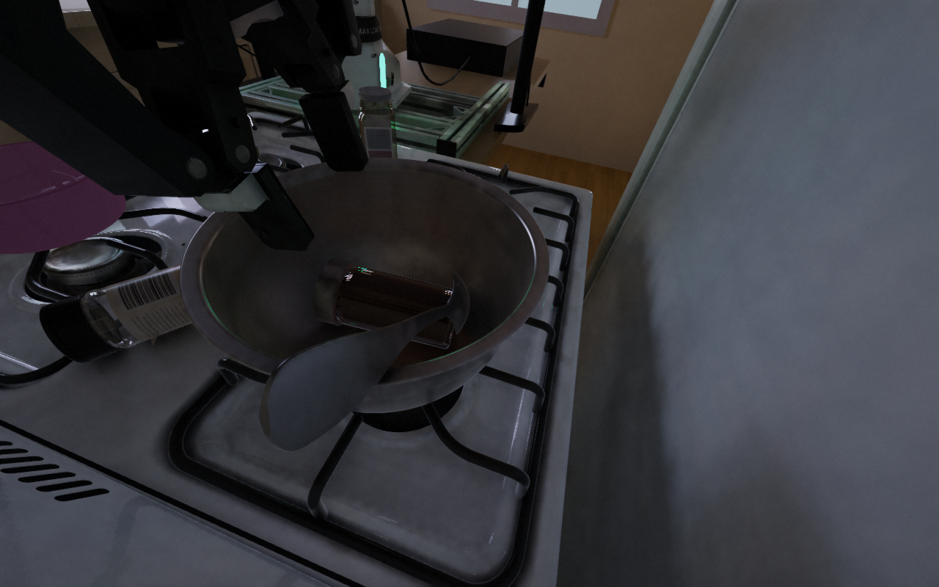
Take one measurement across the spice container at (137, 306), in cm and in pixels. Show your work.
True span ≈ 4.4 cm
Endpoints: (129, 279), (147, 340)
Apparent span = sqrt((147 - 129)^2 + (340 - 279)^2) = 64 px
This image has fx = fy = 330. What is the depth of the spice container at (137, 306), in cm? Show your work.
Depth = focal length * true span / apparent span = 330 * 4.4 / 64 = 22.7 cm
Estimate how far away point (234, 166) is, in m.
0.102
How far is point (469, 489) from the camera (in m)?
0.221
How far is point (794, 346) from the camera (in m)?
0.168
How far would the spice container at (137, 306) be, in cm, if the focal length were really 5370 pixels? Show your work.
Depth = focal length * true span / apparent span = 5370 * 4.4 / 64 = 369.2 cm
